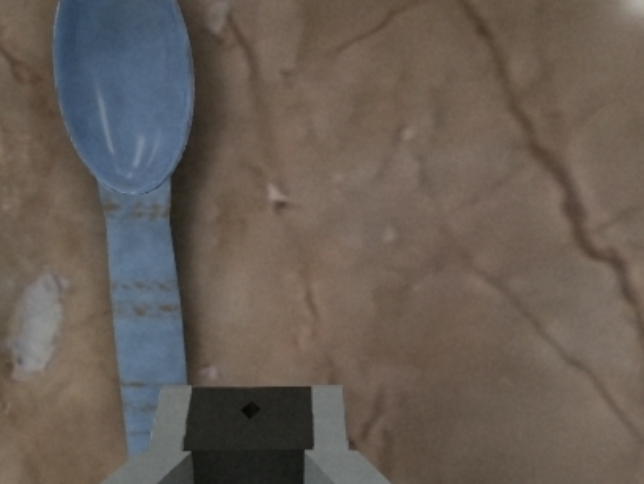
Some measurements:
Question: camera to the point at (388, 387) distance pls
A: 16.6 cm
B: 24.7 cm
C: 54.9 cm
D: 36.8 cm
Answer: B: 24.7 cm

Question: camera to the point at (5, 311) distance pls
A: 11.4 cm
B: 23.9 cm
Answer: B: 23.9 cm

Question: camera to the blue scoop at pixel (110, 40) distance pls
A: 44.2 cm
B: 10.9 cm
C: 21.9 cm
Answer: C: 21.9 cm

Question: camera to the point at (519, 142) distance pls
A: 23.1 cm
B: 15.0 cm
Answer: A: 23.1 cm

